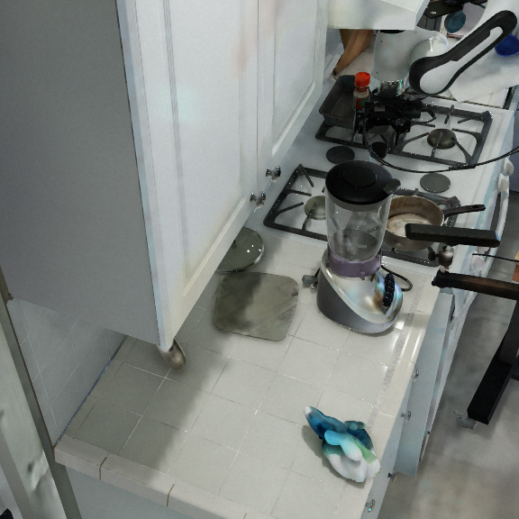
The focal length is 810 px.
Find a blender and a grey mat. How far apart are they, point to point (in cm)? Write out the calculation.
Blender: at (361, 299), depth ≈ 179.6 cm
Grey mat: at (235, 312), depth ≈ 191.5 cm
Offset across the image ≈ 27.2 cm
Depth offset = 191.5 - 179.6 = 11.9 cm
Distance = √(offset across the image² + depth offset²) = √(27.2² + 11.9²) = 29.7 cm
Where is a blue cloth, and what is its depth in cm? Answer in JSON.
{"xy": [348, 441], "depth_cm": 156.9}
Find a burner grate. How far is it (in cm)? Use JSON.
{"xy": [294, 177], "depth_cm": 226.9}
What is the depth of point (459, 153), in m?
2.331
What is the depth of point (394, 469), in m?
2.580
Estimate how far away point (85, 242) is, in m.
1.186
